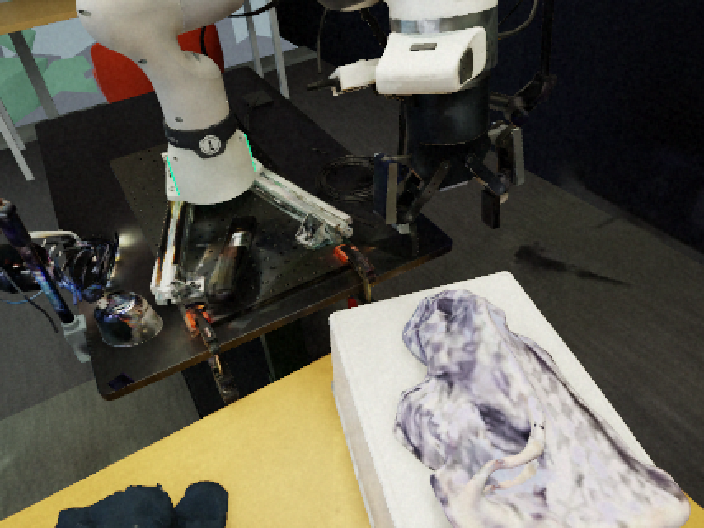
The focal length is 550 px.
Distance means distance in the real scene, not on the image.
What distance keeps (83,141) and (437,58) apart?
1.184 m

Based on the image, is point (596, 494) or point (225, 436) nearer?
point (596, 494)

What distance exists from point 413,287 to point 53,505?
58.29 inches

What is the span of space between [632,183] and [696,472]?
1.114m

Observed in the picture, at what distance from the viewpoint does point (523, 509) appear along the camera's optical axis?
499 mm

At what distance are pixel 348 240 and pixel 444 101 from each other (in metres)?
0.510

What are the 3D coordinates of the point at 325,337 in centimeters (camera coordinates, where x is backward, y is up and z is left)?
(-189.8, -25.4, 9.2)

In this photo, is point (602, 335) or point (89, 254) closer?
point (89, 254)

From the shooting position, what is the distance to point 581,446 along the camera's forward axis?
21.91 inches

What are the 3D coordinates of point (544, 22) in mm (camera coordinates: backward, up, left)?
(-842, 368, -294)

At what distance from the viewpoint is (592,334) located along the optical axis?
1.832 metres

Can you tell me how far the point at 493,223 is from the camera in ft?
1.855

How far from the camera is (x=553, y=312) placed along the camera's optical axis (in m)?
1.914

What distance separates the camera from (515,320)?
721 mm

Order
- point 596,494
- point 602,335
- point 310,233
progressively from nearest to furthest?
point 596,494 → point 310,233 → point 602,335

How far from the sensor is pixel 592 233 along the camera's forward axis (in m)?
2.217

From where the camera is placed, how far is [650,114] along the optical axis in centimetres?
196.9
